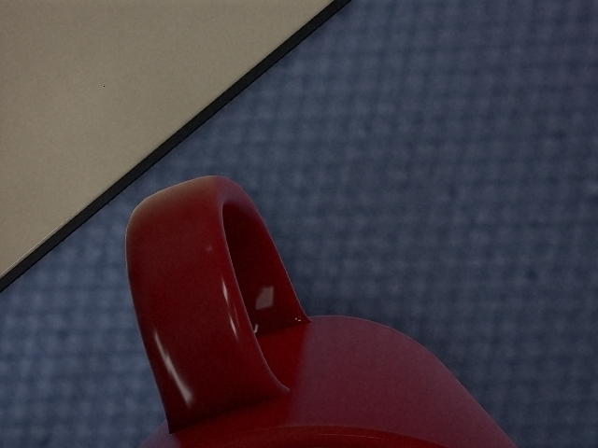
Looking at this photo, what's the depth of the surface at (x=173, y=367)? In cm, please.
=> Approx. 7.1 cm.
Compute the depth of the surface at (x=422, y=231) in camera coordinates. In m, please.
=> Approx. 0.153 m.
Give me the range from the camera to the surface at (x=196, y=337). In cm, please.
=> Approx. 7.1 cm.
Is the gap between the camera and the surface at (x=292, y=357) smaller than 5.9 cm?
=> No.
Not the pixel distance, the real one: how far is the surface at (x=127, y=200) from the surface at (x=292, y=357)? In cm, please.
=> Approx. 7.5 cm.
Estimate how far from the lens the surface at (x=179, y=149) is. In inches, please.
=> Approx. 6.1 in.
